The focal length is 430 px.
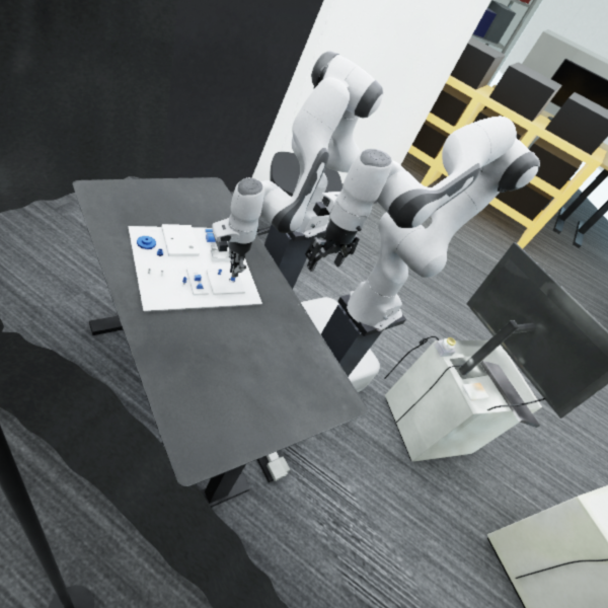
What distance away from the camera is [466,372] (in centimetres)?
184.7

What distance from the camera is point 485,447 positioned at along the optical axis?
2331mm

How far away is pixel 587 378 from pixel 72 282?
2.296 metres

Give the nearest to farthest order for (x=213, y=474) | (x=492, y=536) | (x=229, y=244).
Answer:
(x=213, y=474) < (x=229, y=244) < (x=492, y=536)

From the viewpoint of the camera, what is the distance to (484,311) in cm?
190.3

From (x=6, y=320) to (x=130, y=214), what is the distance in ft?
2.971

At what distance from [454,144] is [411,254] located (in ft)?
1.067

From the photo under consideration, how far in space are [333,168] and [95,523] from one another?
154.3 centimetres

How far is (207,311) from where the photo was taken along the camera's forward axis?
1.346 m

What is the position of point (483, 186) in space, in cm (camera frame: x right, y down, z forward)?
(50.7, -33.2, 124.7)

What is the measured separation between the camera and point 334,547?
172.2 centimetres

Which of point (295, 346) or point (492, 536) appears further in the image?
point (492, 536)

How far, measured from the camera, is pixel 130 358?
1972 millimetres

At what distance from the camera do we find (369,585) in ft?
5.487

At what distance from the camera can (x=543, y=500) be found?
2228 millimetres

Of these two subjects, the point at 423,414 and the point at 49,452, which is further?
the point at 423,414

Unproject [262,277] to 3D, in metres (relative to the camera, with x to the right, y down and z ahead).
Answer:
(-0.150, -0.097, 1.536)

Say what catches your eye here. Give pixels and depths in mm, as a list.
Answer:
- monitor [587, 359]: 1541 mm
- white task board [193, 257]: 1473 mm
- cabinet [534, 545]: 1759 mm
